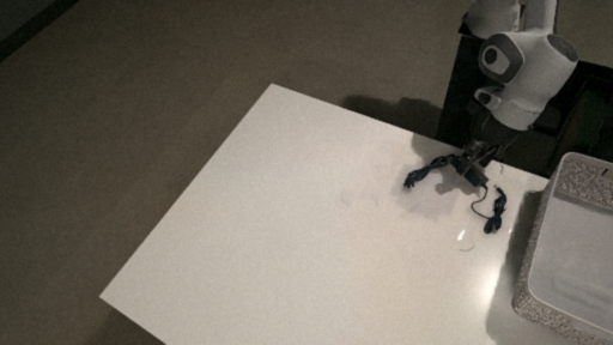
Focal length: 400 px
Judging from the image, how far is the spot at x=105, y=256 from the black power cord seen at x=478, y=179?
5.4 feet
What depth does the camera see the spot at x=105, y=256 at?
6.0 feet
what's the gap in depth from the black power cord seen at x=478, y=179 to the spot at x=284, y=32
5.4 feet
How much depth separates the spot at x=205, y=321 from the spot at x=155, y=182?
3.8 feet
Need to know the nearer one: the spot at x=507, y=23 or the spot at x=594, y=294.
the spot at x=594, y=294
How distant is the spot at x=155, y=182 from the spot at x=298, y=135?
3.9 feet
